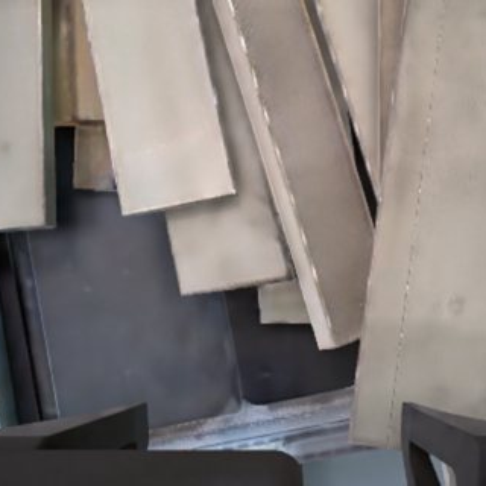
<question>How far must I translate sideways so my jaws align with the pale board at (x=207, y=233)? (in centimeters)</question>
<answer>4 cm left</answer>
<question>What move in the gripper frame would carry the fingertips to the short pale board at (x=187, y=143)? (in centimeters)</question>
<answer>5 cm left / 7 cm up / 17 cm forward</answer>
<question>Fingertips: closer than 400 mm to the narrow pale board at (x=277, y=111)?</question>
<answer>Yes</answer>
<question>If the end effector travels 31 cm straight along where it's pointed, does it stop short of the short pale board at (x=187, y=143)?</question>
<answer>No</answer>
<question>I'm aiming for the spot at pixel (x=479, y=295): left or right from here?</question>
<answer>Right</answer>
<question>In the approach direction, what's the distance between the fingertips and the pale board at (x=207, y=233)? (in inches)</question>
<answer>Roughly 7 in</answer>
